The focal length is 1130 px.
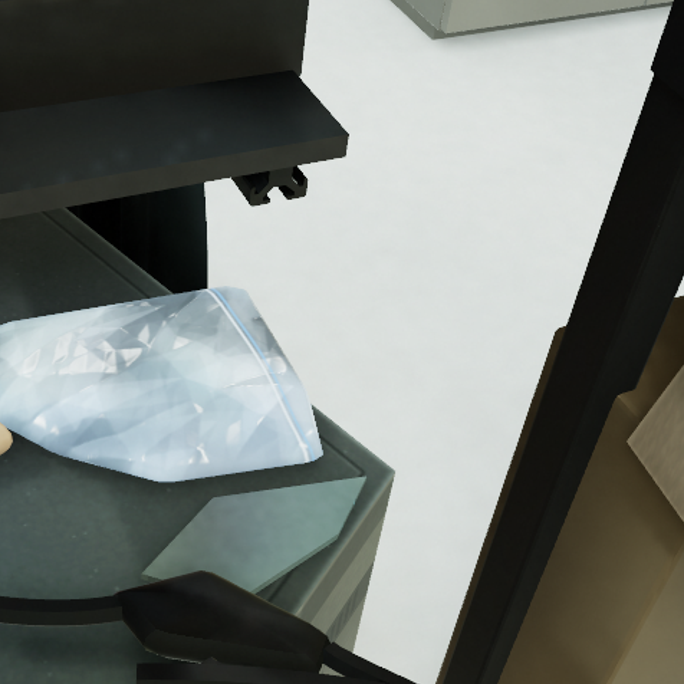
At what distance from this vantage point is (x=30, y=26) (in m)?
0.32

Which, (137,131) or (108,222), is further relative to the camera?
(108,222)

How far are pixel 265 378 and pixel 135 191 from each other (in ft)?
0.68

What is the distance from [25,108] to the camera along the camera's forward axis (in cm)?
33.8

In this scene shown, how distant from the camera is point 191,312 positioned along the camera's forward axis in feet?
1.80

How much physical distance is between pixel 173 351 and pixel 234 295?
0.06 meters

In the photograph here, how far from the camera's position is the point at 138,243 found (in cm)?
69.3

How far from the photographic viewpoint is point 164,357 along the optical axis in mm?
518

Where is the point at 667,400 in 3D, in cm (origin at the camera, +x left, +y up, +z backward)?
(-19.1, -3.5, -67.5)

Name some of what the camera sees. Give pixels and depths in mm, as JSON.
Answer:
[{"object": "plastic bag", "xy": [217, 364], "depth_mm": 521}]

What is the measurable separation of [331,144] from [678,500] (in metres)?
0.42

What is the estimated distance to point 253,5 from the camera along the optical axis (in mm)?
353

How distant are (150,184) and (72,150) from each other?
2.4 cm

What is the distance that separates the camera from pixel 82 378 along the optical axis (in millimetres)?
502

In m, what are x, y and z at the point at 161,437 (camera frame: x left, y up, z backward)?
(0.078, -0.041, -0.484)

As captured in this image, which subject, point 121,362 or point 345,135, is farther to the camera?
point 121,362

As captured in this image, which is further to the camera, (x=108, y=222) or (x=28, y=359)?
(x=108, y=222)

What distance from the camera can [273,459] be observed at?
1.613 ft
